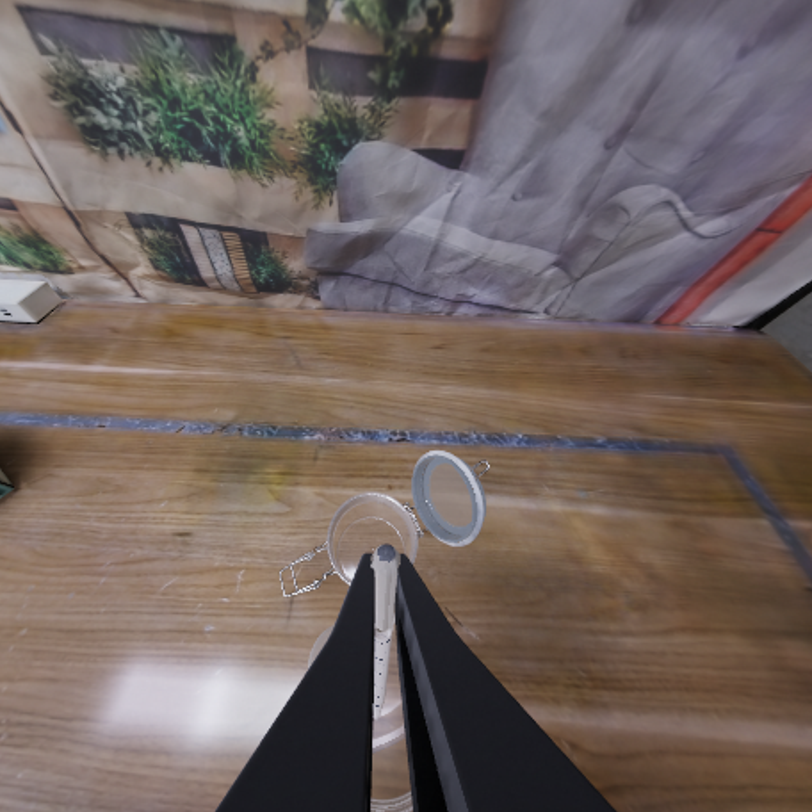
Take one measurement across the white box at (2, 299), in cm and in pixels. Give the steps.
True span ≈ 8.0 cm
Endpoints: (1, 322), (3, 279)
Apparent span = √((3 - 1)² + (322 - 279)²) = 43 px
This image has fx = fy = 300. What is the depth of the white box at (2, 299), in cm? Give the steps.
Distance from the camera = focal length · true span / apparent span = 300 · 8.0 / 43 = 55.8 cm
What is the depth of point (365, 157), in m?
0.37
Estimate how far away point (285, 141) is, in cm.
36.4
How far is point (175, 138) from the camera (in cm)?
37.6
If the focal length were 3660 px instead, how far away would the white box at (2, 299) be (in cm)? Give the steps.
Distance from the camera = focal length · true span / apparent span = 3660 · 8.0 / 43 = 680.9 cm
